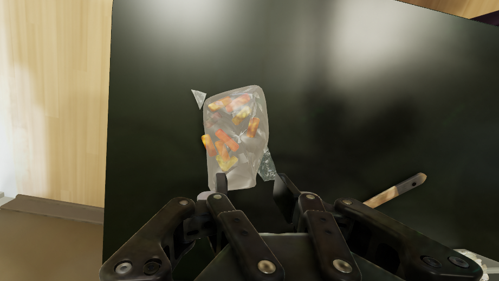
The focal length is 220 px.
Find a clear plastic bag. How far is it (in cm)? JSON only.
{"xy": [246, 116], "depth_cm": 27.3}
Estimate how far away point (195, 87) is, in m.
0.290
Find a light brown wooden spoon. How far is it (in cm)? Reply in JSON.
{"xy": [406, 184], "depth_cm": 33.2}
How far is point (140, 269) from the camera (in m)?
0.076
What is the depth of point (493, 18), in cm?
43.0
